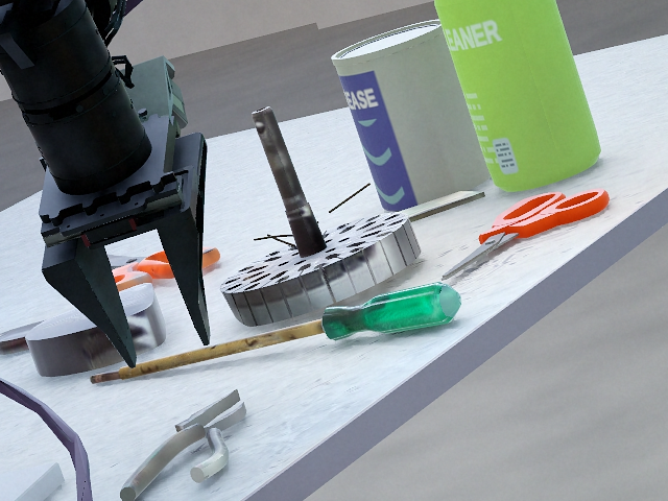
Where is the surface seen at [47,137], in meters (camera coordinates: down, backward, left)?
(-0.061, -1.614, 0.155)

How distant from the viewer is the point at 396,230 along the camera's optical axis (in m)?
1.925

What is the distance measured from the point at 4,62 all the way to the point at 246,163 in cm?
102.8

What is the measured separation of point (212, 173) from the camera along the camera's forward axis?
2.624 m

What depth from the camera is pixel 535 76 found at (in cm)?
205.5

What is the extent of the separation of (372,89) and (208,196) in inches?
15.85

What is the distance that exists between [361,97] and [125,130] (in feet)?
1.775

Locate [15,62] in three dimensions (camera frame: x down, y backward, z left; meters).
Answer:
(-0.101, -1.589, 0.170)

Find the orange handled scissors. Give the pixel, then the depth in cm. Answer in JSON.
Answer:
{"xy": [547, 210], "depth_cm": 194.2}

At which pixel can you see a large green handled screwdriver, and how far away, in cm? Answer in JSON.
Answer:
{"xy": [385, 308], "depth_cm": 177.0}

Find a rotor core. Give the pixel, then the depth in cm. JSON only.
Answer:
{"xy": [283, 296], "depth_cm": 190.5}

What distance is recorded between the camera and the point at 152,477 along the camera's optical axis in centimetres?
161.7

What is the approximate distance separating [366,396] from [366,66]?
52.0cm

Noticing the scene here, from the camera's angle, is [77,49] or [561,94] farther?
[561,94]

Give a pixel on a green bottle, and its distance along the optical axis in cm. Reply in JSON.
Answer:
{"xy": [550, 138], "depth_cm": 206.2}

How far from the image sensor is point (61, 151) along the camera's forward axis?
1.616m

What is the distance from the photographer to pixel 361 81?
213.8 cm

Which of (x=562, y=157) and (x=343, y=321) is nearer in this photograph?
(x=343, y=321)

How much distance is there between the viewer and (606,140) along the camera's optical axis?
2167 millimetres

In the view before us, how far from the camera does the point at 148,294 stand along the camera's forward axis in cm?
201.4
